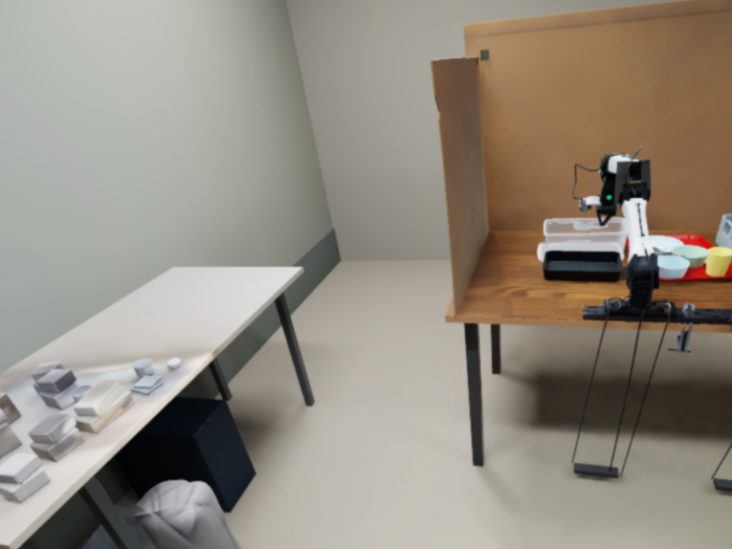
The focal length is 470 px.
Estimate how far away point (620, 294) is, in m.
1.560
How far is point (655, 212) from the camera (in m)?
1.986
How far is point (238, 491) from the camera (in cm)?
193.8
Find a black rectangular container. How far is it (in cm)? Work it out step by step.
Position in the image: (555, 263)
Edges: (542, 266), (621, 266)
Apparent size = 621 - 542 = 79 px
Actual size ≈ 27.4 cm
Distance = focal length · actual size / apparent size = 470 · 27.4 / 79 = 163.0 cm
